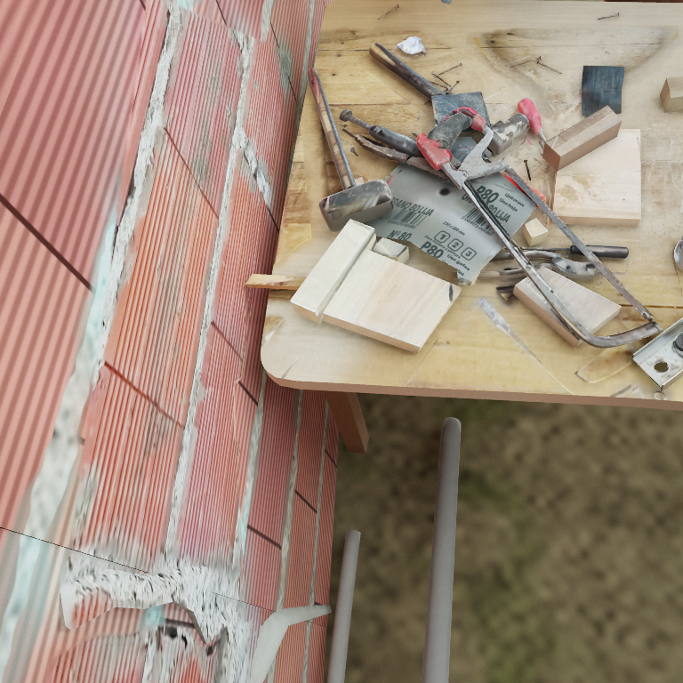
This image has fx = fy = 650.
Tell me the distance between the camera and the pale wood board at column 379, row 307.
About 0.907 m.

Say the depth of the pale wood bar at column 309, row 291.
About 0.912 m.

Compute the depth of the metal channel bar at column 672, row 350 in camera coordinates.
About 0.848 m.

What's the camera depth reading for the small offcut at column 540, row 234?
About 0.950 m.

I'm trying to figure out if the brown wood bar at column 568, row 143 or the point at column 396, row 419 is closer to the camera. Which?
The brown wood bar at column 568, row 143.

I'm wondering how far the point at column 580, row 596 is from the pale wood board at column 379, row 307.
About 0.928 m.

